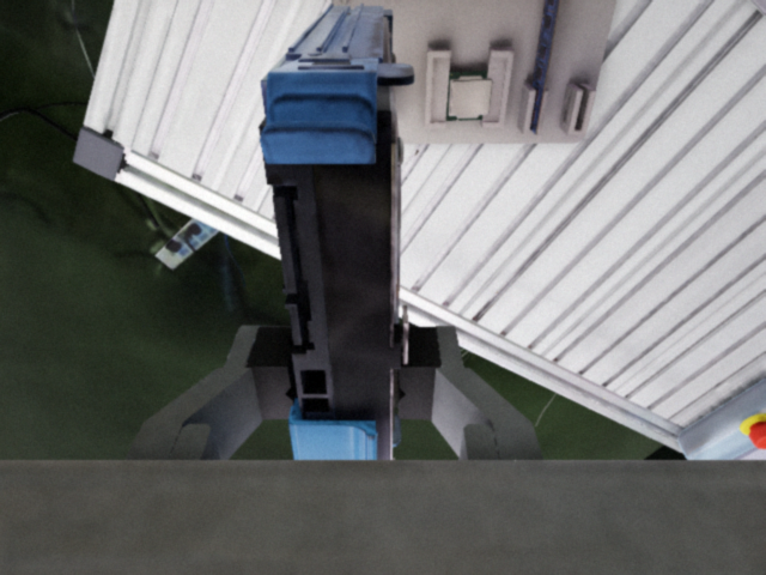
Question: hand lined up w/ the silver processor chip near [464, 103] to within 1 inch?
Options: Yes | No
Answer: No

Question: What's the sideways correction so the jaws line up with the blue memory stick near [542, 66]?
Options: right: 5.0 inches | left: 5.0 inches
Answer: right: 5.0 inches

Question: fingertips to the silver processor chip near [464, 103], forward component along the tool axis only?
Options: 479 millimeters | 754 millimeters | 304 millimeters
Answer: 304 millimeters

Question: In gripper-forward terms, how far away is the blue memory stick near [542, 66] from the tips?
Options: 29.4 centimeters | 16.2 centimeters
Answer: 29.4 centimeters

